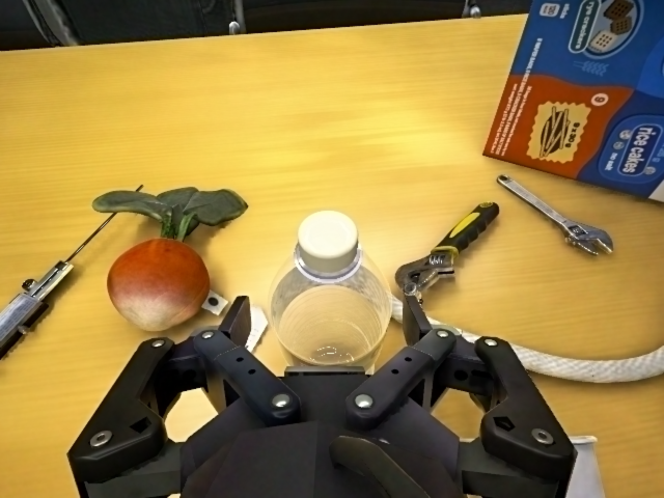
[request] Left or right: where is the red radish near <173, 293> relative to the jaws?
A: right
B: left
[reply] B: left
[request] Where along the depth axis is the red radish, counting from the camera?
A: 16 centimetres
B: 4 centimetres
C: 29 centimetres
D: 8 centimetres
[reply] C: 29 centimetres
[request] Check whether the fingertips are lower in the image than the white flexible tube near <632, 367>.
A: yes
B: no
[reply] B: no
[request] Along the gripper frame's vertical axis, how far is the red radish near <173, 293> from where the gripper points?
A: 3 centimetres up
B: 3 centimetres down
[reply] B: 3 centimetres down
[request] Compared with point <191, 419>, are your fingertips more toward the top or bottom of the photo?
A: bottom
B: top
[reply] B: top
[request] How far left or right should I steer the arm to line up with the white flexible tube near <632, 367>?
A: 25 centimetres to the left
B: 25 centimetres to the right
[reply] B: 25 centimetres to the right
